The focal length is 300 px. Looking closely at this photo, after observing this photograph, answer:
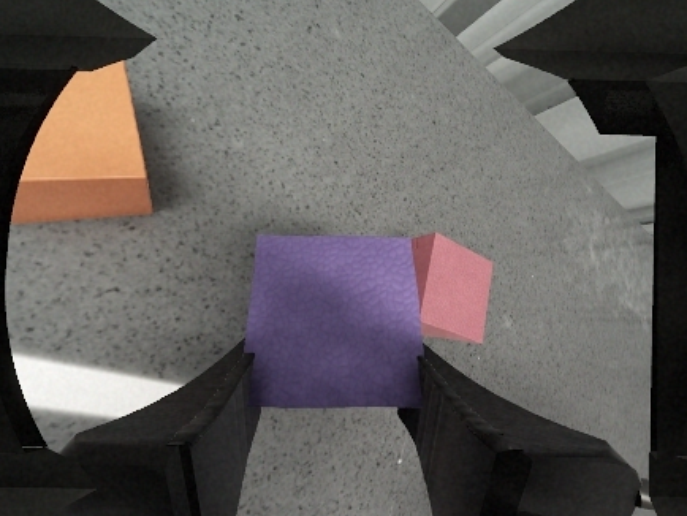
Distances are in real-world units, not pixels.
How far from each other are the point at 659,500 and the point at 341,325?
0.094 metres

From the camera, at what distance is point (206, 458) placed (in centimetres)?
5.8

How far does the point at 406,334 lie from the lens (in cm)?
10.5

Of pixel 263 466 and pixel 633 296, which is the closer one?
pixel 263 466

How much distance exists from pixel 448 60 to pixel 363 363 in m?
0.354

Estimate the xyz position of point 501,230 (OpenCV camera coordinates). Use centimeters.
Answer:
(17.1, -2.9, 34.8)

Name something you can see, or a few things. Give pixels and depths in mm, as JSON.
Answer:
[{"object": "purple block", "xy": [334, 288], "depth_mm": 110}]

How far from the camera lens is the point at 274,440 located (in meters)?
0.193

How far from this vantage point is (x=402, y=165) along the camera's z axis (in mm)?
285

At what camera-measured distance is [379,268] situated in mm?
115

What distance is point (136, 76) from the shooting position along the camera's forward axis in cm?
18.1

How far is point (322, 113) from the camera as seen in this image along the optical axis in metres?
0.247

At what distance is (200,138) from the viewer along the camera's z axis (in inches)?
7.69

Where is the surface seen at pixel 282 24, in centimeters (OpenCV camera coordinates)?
(-4.8, -17.7, 23.9)

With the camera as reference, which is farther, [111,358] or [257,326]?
[111,358]

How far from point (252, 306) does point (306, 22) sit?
25.0 cm

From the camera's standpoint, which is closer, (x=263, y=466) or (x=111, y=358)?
(x=111, y=358)

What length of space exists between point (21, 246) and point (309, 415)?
19.2 centimetres
